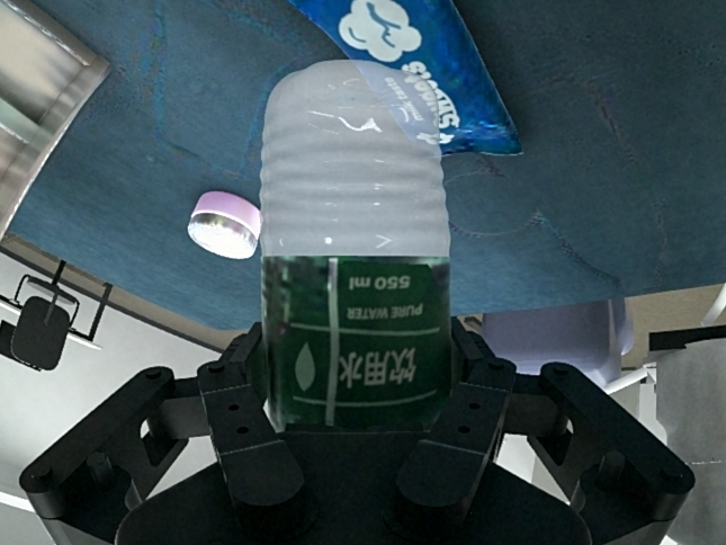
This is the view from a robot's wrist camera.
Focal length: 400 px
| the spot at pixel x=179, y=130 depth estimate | 0.240 metres |
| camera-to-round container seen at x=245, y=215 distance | 0.306 metres |
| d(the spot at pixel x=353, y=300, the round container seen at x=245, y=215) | 0.226 metres |
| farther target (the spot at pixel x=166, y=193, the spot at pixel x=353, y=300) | The spot at pixel x=166, y=193 |
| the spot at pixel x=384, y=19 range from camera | 0.133 metres |
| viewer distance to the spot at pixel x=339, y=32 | 0.144 metres |
